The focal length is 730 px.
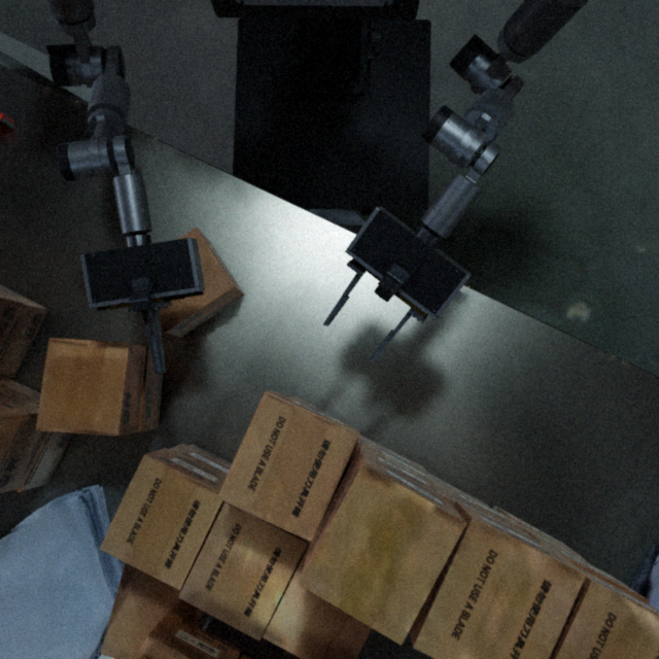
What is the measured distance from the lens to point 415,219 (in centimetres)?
198.0

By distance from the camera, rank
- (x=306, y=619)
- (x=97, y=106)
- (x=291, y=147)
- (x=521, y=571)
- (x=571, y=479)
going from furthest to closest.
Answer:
(x=291, y=147) → (x=571, y=479) → (x=97, y=106) → (x=306, y=619) → (x=521, y=571)

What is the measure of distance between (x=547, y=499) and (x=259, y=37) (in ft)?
4.370

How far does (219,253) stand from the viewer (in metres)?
1.408

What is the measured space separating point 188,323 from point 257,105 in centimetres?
78.3

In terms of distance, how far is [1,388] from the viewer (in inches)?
48.24

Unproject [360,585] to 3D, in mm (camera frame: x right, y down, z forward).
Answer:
(33, 270, 766)

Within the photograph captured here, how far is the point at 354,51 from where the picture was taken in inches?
66.80

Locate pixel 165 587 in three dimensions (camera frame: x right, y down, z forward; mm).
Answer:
(-254, 399, 1123)

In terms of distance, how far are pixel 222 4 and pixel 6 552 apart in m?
1.022

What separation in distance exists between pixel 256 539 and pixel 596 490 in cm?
69.3

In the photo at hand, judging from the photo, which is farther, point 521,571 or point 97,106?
point 97,106

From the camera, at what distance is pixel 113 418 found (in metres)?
1.147

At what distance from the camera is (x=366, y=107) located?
6.095 feet

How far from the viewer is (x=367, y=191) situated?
1841 mm

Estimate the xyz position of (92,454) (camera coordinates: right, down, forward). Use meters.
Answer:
(-0.453, 0.239, 1.385)

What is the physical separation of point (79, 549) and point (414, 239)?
32.75 inches

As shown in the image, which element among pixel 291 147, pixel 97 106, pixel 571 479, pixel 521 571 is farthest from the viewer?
pixel 291 147

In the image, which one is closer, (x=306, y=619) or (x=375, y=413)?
(x=306, y=619)

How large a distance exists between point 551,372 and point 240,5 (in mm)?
843

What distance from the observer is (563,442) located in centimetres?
136.3

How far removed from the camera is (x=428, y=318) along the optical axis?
1.388 metres
